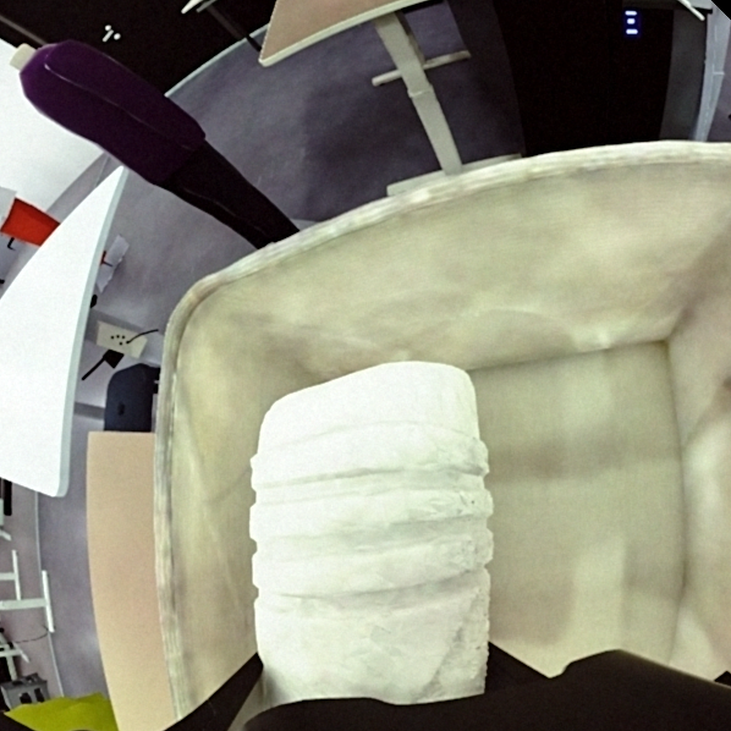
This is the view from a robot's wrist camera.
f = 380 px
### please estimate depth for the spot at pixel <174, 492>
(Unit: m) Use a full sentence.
The distance from the camera to the spot at pixel <174, 492> is 0.117 metres.

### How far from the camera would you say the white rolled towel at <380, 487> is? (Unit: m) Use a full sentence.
Seen from the camera, the white rolled towel at <380, 487> lies at a depth of 0.097 metres.

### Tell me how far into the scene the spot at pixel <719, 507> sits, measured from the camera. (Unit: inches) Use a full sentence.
The estimated depth of the spot at pixel <719, 507> from the camera is 4.4 inches.

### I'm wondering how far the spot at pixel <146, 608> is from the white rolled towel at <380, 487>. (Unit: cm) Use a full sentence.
The distance of the white rolled towel at <380, 487> from the spot at pixel <146, 608> is about 33.9 centimetres.

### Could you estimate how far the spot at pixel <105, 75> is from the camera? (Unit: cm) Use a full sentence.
The distance from the camera to the spot at pixel <105, 75> is 53.8 centimetres.

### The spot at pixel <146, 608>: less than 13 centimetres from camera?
No

